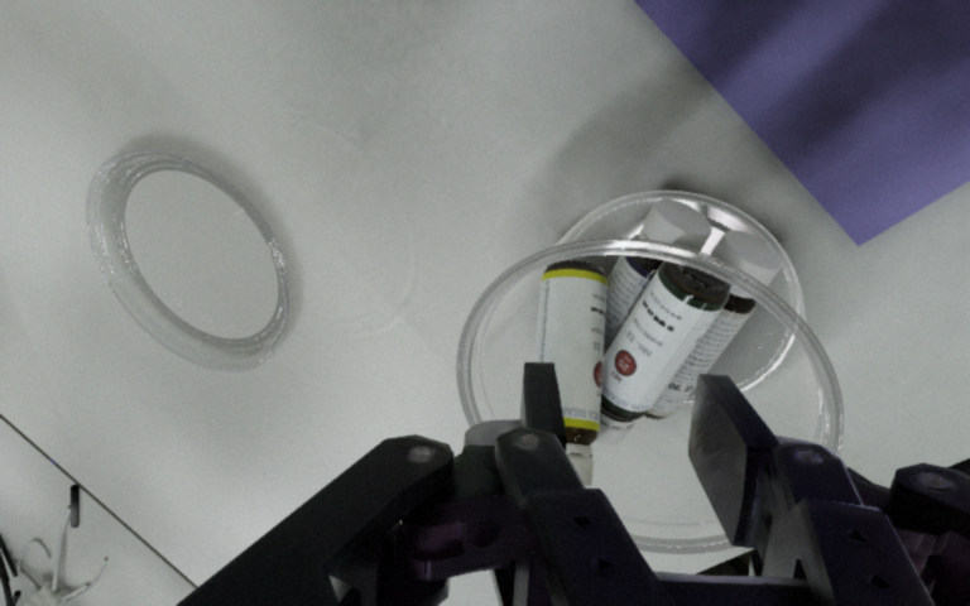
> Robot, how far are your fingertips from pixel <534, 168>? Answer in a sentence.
Distance from the claw tips to pixel <534, 168> is estimated at 12.8cm.
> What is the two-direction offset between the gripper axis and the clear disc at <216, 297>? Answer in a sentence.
The alignment correction needed for the clear disc at <216, 297> in the end effector's frame is 17.7cm left and 3.4cm down.
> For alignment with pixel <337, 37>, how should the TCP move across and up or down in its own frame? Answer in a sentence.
The alignment correction needed for pixel <337, 37> in the gripper frame is 9.2cm left and 8.9cm up.
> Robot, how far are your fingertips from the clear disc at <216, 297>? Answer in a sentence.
Distance from the claw tips to the clear disc at <216, 297> is estimated at 26.7cm.
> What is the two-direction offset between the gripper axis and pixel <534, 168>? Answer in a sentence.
To center pixel <534, 168> on the tool axis, the gripper moves 1.6cm left and 4.1cm up.
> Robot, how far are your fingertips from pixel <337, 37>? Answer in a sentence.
Distance from the claw tips to pixel <337, 37> is estimated at 18.8cm.
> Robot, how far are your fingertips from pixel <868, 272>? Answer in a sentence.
Distance from the claw tips to pixel <868, 272> is estimated at 12.9cm.
